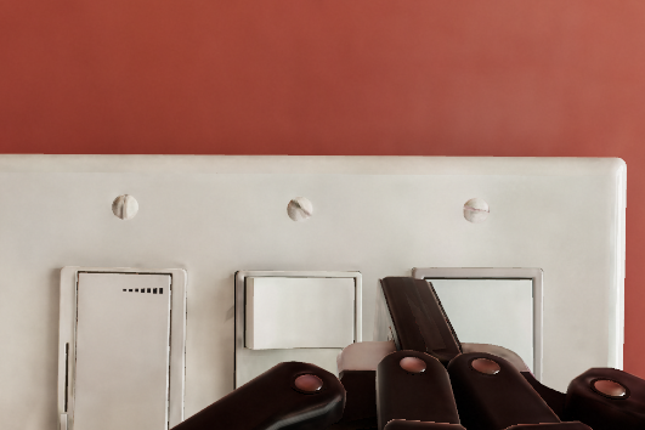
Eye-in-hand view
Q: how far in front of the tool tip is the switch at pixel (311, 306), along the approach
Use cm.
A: 1.9 centimetres.
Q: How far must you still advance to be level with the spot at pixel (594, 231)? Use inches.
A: 1.1 inches.
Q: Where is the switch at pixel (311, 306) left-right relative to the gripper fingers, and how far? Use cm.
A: Left: 1.9 centimetres.
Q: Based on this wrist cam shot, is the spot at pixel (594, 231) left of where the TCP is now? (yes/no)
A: No.
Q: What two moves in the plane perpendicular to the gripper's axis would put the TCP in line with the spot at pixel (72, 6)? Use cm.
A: Left: 8.4 centimetres; up: 6.3 centimetres.
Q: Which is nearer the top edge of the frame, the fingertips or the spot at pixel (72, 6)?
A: The spot at pixel (72, 6).
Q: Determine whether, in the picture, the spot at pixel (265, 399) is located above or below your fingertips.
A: Below.
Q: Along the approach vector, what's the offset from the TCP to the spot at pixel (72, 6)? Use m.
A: 0.058 metres.
